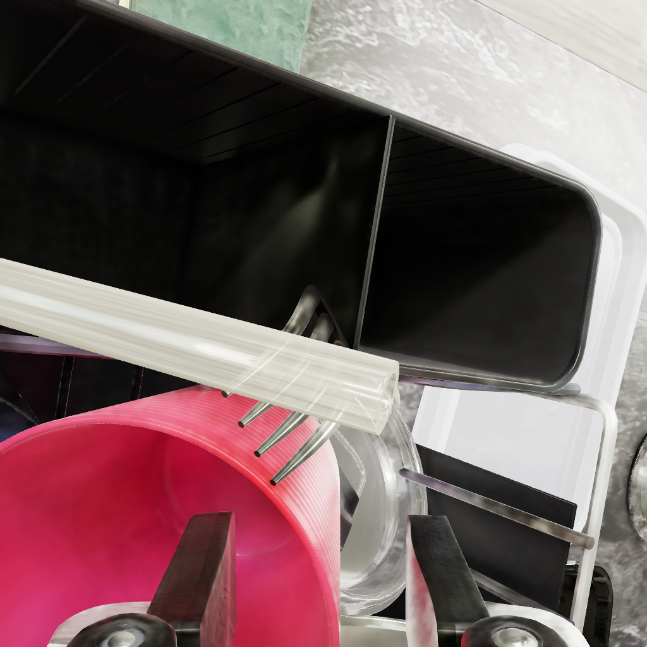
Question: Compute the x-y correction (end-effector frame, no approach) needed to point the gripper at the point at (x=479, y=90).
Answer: Right by 0.086 m and up by 0.135 m

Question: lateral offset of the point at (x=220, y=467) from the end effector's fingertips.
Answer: Left by 0.029 m

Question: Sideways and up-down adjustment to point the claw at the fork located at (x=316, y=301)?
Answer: Left by 0.001 m and up by 0.045 m

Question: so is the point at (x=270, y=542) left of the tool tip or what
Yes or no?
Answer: Yes

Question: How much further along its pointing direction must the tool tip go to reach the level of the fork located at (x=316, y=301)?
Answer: Approximately 0.018 m

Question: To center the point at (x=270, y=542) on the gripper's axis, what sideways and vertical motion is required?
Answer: Left by 0.014 m and down by 0.030 m

